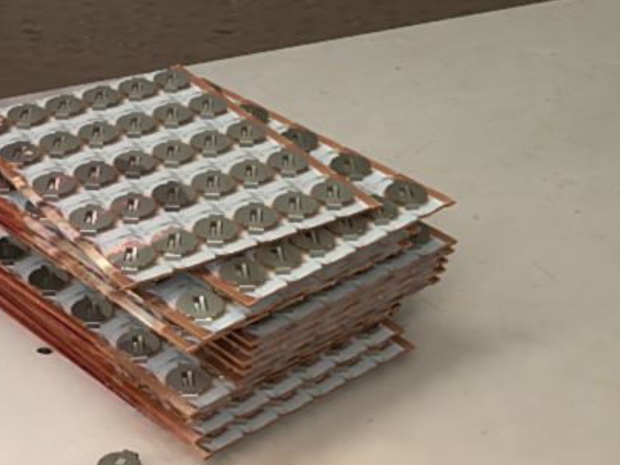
Measured from the camera, the filled board at pixel [122, 189] is 22.0 inches away.
The point at [353, 293] lies at roughly 22.0 inches from the camera.
The picture puts the point at [217, 149] at a depth of 23.2 inches.
